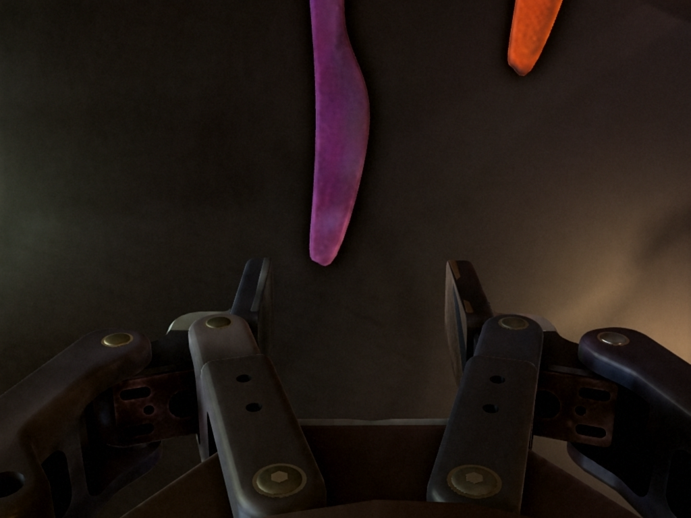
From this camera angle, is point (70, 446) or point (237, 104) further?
point (237, 104)

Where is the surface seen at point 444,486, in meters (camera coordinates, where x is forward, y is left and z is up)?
(0.099, -0.013, -0.029)

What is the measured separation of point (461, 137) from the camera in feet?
0.972

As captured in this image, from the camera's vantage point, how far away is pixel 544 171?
299mm

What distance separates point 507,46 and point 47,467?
0.746ft

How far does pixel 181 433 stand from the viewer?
0.152 m

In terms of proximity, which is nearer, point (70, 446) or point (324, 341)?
point (70, 446)

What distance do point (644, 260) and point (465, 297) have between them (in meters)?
0.161

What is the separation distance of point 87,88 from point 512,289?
178 mm

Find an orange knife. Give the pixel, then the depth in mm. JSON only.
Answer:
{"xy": [523, 29], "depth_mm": 288}

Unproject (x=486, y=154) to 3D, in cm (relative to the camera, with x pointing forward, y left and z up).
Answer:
(29.7, -5.4, 4.0)

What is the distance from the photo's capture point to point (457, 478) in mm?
100

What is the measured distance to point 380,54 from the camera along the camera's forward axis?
0.956 ft

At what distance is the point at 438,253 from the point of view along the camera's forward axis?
0.987 feet

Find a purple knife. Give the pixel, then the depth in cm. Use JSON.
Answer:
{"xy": [328, 220], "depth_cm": 29.2}

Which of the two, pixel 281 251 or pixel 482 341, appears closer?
pixel 482 341

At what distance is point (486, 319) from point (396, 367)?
0.146m

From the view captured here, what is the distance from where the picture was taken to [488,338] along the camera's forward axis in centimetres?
14.7

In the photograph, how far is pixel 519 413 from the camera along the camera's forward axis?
0.115m
